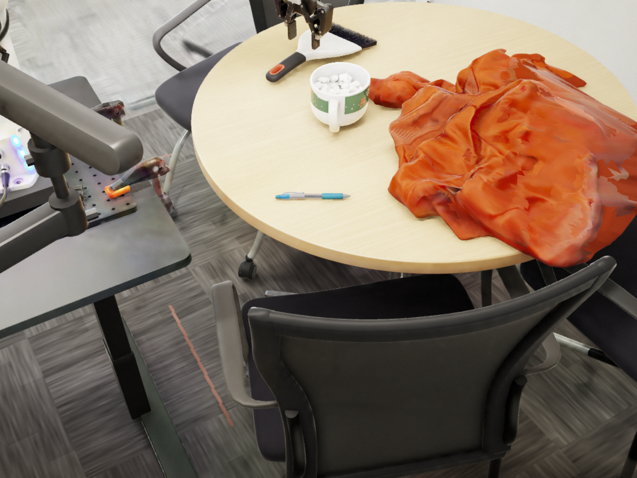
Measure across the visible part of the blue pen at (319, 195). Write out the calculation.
Physical span ~ 13.6 cm
Opposite edges: (275, 195), (350, 196)
Span in pixels = sqrt((350 - 275)**2 + (196 - 195)**2) = 75 px
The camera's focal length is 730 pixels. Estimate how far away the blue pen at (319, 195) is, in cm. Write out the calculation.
Depth = focal length * physical span / span in pixels = 730 * 13.6 / 75 = 132.4 cm
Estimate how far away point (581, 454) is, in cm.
171.4
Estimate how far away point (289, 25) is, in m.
1.549
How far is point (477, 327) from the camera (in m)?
0.888
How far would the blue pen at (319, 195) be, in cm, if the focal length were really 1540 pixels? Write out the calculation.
Depth = focal length * physical span / span in pixels = 1540 * 13.6 / 75 = 279.3 cm
